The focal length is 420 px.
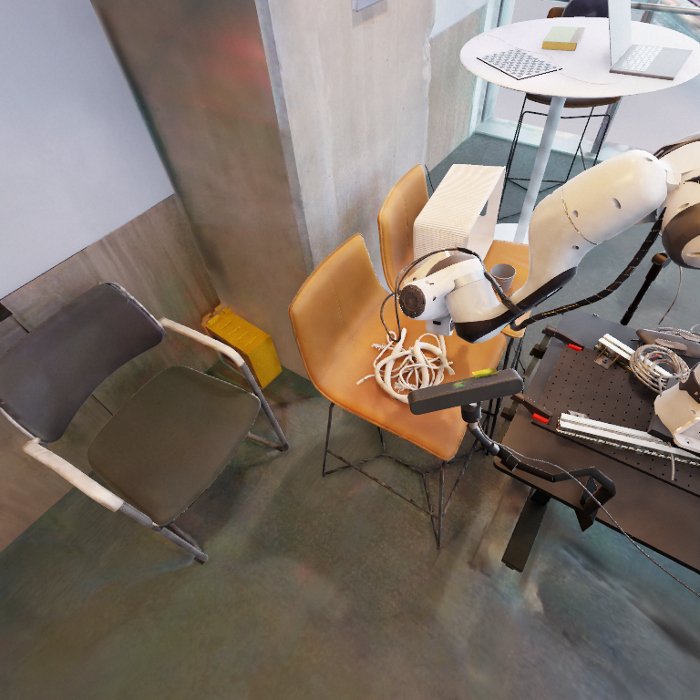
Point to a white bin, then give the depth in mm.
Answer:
(458, 221), 1160 mm

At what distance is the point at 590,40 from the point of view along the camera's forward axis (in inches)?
72.55

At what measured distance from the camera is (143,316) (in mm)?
1444

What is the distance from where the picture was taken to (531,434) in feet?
3.455

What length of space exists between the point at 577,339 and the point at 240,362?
1.044 metres

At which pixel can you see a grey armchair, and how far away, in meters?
(56, 365), 1.283 meters

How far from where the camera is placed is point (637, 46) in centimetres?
171.7

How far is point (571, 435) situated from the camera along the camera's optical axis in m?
1.019

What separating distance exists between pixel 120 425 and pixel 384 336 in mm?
962

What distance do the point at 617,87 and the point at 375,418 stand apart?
4.908 ft

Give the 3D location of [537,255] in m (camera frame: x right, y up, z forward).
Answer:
(0.308, 0.155, 0.697)

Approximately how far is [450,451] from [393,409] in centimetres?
18.5

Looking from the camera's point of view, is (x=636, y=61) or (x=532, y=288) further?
(x=636, y=61)

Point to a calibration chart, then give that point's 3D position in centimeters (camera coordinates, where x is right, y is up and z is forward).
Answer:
(505, 60), at (64.7, 120.4, 176.1)

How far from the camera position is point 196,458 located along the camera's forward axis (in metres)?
1.373

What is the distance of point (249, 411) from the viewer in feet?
4.837

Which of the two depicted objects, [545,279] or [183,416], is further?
[183,416]

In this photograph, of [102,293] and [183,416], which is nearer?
[102,293]

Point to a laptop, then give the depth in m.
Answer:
(652, 61), 1.611 m

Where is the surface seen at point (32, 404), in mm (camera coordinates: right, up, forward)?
(-921, -157, 1227)

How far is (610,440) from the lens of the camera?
3.231 feet

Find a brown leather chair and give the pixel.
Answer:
[350, 321]
